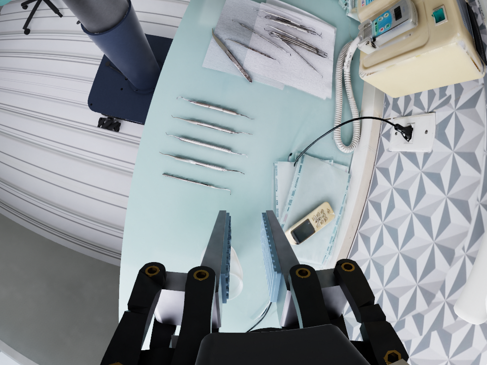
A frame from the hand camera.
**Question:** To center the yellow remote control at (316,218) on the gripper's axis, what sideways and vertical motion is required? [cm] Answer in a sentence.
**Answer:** To center the yellow remote control at (316,218) on the tool axis, the gripper moves 16.5 centimetres right and 14.8 centimetres down.

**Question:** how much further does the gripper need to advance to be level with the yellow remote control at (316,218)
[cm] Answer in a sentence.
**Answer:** Along the gripper's pointing direction, the yellow remote control lies ahead of the fingertips by 27.3 centimetres.

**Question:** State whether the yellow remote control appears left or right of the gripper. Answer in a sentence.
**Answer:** The lateral correction needed for the yellow remote control is to the right.

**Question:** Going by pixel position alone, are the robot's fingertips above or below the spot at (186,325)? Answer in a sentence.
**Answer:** In the picture, the robot's fingertips are above the spot at (186,325).

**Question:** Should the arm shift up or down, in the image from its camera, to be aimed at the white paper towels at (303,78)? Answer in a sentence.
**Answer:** Judging by the wrist camera, the tool tip reaches alignment with the white paper towels by moving up.

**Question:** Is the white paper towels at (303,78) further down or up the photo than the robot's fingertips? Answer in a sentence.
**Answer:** In the photo, the white paper towels at (303,78) appears further up.

